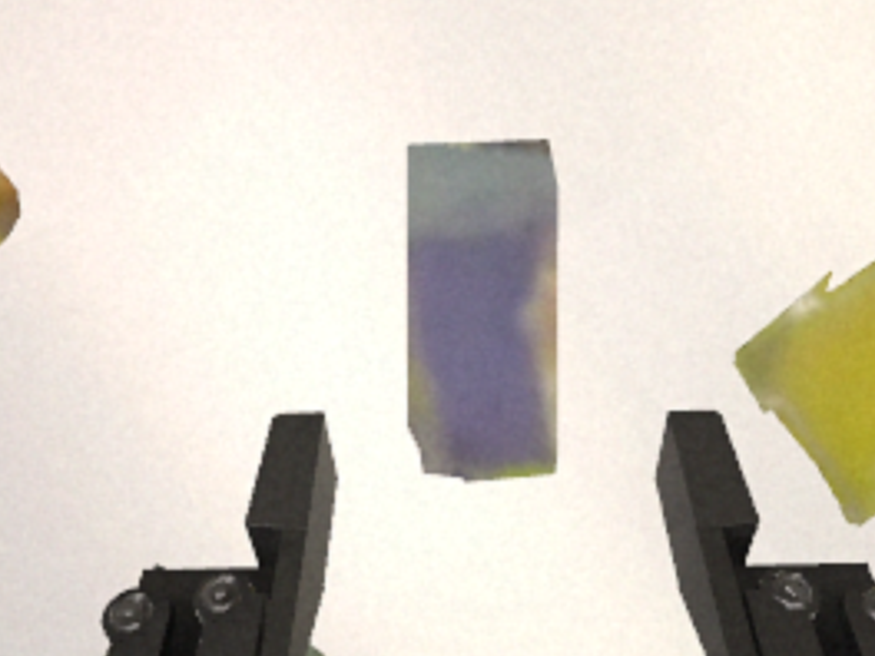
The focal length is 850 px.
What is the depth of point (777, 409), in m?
0.143
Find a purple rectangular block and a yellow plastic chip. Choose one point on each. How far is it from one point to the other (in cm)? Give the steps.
Purple rectangular block: pixel (508, 230), depth ≈ 13.9 cm
Yellow plastic chip: pixel (866, 419), depth ≈ 14.3 cm
Offset across the image ≈ 6.8 cm
Depth offset = 14.3 - 13.9 = 0.4 cm
Total distance = √(offset across the image² + depth offset²) = √(6.8² + 0.4²) = 6.8 cm
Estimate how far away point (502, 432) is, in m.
0.144
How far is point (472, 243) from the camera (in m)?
0.140
